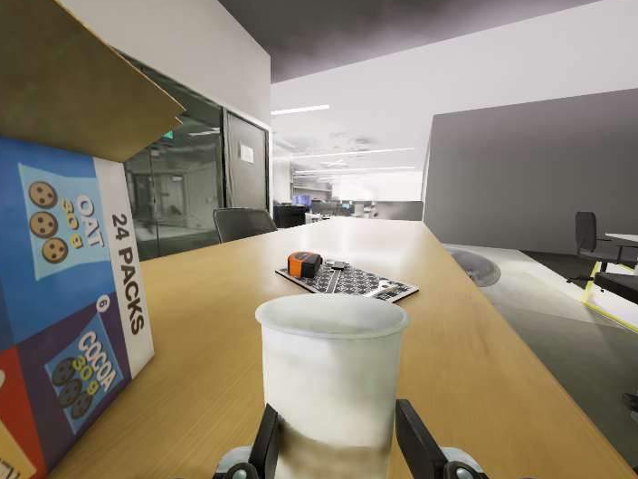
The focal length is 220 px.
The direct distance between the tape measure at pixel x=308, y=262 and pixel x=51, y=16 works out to 48 centimetres.
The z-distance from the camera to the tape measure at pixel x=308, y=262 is 53 centimetres.
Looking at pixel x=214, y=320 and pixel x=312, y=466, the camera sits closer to pixel x=312, y=466.
